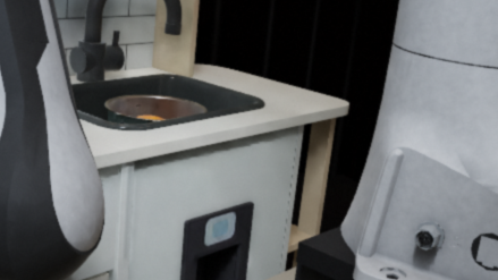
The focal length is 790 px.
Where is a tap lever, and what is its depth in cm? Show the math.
Pixel: (119, 59)
Edge pixels: (118, 30), (118, 70)
Span in the image = 70 - 30 = 40 px
Physical span ≈ 4.9 cm
Distance = focal length × physical span / span in the image = 790 × 4.9 / 40 = 96.8 cm
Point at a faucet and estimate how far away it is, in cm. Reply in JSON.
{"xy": [95, 11], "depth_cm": 94.2}
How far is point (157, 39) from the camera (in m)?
1.07
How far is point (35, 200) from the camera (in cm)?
41.2
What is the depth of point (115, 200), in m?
0.75
